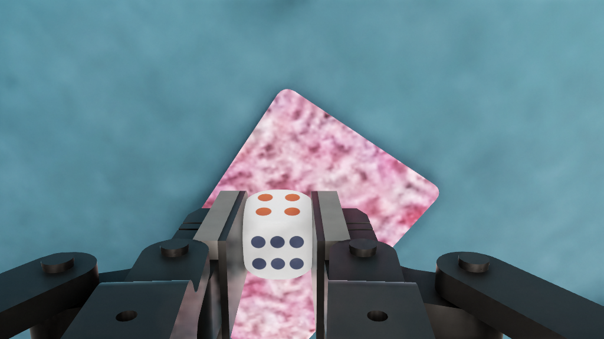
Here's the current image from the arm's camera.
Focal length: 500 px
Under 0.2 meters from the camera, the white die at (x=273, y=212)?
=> yep
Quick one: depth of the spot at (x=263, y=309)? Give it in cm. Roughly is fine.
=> 17
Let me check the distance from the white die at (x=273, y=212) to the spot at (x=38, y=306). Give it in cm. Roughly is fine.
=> 6
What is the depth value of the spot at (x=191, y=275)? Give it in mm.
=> 81
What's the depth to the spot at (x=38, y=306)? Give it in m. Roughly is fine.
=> 0.07
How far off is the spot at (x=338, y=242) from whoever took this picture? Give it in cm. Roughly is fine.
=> 9
